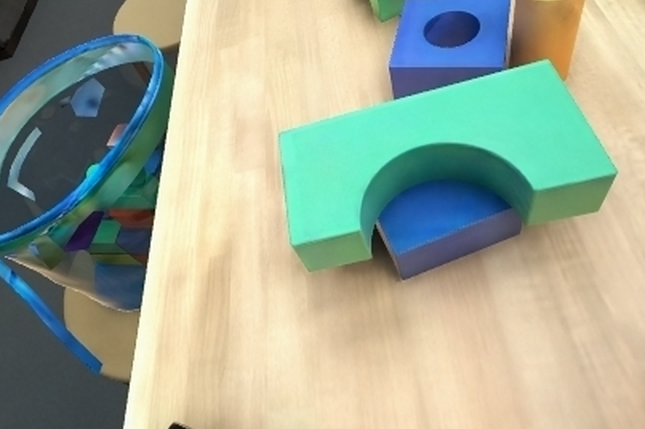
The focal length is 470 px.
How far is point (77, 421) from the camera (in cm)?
134.7
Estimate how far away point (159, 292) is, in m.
0.333
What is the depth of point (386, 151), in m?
0.250
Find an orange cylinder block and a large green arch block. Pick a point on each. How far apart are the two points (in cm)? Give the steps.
Orange cylinder block: pixel (552, 16), depth ≈ 28.1 cm
Large green arch block: pixel (348, 184), depth ≈ 24.5 cm
Difference in the image plane ≈ 16.0 cm
Depth difference = 28.1 - 24.5 = 3.6 cm
Straight-line distance = √(difference in the image plane² + depth difference²) = √(16.0² + 3.6²) = 16.4 cm
